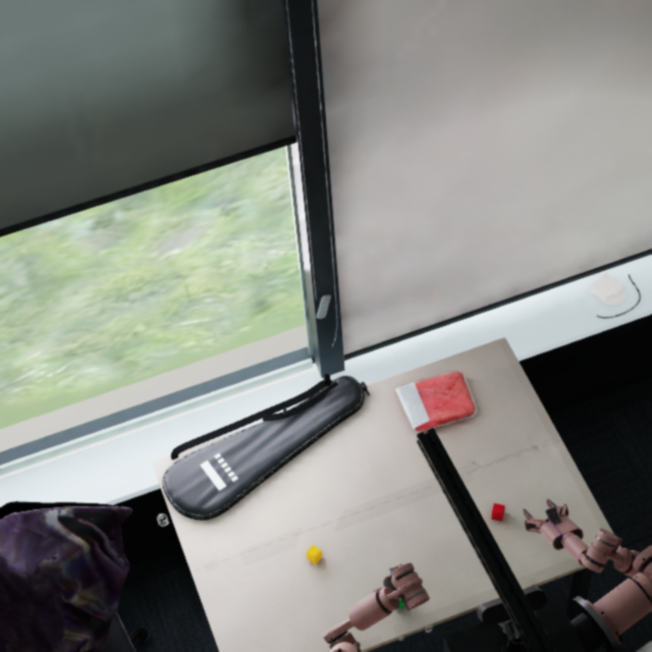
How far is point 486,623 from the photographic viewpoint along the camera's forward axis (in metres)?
3.286

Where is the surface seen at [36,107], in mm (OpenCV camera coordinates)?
(-683, -515, 3466)

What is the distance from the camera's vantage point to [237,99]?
3690 mm

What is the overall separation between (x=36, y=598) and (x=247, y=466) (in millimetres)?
702

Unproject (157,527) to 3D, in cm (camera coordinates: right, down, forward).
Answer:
(-55.7, 66.5, 485.9)

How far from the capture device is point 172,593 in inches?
194.43

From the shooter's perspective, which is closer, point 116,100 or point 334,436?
point 116,100

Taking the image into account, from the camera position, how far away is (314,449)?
431.6 centimetres

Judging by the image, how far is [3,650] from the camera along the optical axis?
4.151m

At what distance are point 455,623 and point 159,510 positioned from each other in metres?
1.039

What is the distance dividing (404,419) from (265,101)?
112.3 cm

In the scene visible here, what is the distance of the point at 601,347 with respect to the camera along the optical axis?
5010 mm

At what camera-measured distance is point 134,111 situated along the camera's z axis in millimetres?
3594

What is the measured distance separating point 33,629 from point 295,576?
773mm

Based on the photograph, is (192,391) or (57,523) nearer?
(57,523)

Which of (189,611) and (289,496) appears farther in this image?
(189,611)

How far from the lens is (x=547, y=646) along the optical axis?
2.842 metres

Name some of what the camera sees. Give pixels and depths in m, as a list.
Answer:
- crumpled tissue [598, 287]: 4.898 m
- black racket bag [191, 477]: 4.244 m
- red packet [445, 390]: 4.369 m
